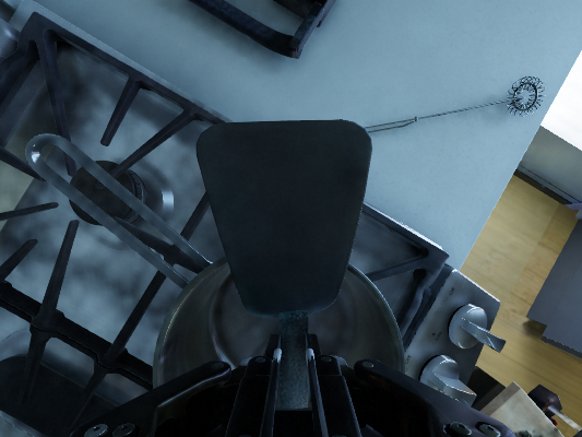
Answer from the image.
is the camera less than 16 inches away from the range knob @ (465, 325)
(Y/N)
Y.
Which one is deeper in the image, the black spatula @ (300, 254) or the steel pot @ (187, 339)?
The steel pot.
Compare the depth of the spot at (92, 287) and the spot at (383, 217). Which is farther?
The spot at (92, 287).
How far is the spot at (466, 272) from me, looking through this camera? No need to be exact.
49 inches.
